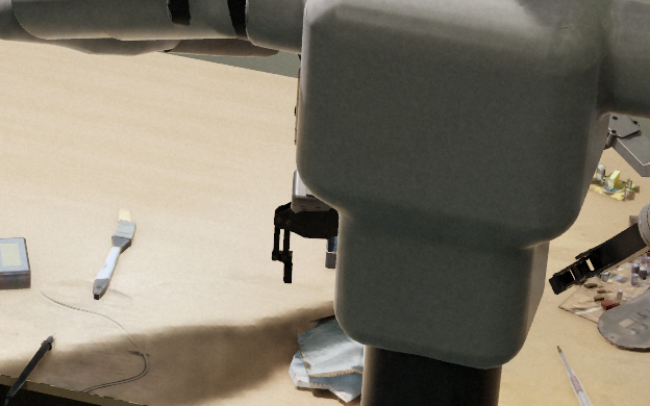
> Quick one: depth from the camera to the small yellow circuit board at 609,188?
11.5ft
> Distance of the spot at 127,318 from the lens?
10.7ft
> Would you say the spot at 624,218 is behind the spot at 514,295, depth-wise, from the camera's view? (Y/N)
Y
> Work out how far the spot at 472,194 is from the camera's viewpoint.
8.8ft
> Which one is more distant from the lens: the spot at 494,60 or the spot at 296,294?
the spot at 296,294
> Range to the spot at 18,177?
11.4ft
